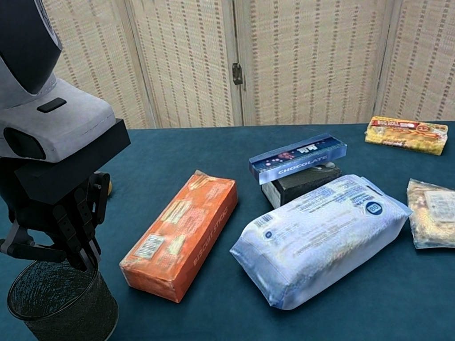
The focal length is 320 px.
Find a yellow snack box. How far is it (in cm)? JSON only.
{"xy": [423, 136], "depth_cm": 65.2}
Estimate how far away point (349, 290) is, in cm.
43.5
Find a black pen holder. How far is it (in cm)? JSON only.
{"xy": [98, 323], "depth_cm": 34.6}
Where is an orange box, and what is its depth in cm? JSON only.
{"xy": [178, 256], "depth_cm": 44.6}
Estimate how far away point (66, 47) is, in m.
0.980
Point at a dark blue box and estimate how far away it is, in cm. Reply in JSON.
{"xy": [263, 168], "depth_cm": 50.9}
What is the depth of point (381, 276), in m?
0.446
